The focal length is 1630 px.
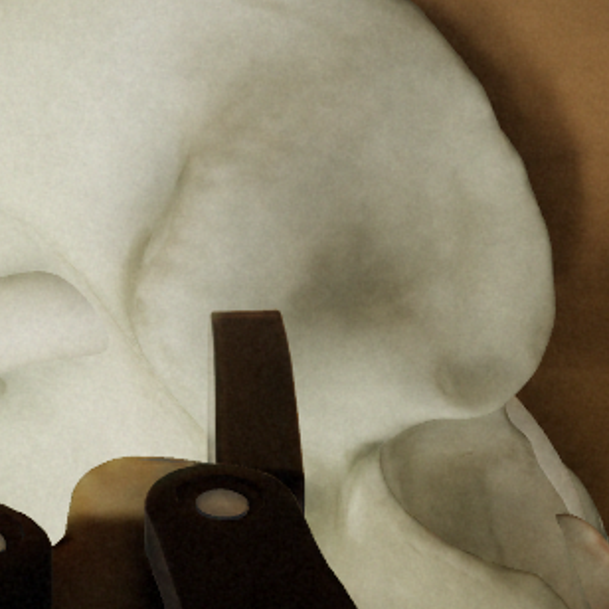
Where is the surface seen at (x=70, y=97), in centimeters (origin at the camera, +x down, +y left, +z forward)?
(-2.6, 3.0, 20.4)

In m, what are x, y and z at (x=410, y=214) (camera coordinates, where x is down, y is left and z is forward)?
(-0.011, -0.013, 0.203)

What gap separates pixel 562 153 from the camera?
21.9 cm

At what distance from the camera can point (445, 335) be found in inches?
7.94

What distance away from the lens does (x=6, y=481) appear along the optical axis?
0.769 ft

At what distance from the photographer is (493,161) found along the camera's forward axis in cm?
20.2

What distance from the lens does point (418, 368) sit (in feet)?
0.653

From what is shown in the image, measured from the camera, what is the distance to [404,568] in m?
0.192

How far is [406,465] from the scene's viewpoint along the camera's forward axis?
0.204m

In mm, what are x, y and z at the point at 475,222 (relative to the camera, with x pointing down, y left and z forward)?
(-10, -21, 203)

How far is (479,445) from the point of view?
21.5cm

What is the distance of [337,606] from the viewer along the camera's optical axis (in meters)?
0.112
